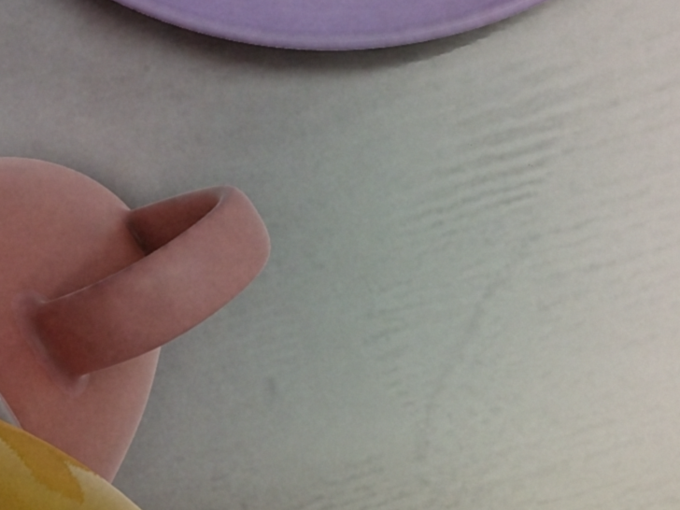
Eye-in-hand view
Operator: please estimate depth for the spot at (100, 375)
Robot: About 177 mm
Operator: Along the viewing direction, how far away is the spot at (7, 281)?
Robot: About 165 mm
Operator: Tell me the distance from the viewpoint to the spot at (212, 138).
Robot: About 237 mm
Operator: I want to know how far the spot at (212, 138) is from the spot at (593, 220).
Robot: About 93 mm
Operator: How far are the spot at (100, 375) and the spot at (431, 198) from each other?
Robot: About 94 mm
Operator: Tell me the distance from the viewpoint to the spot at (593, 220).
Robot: About 233 mm
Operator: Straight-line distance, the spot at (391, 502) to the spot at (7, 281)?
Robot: About 136 mm
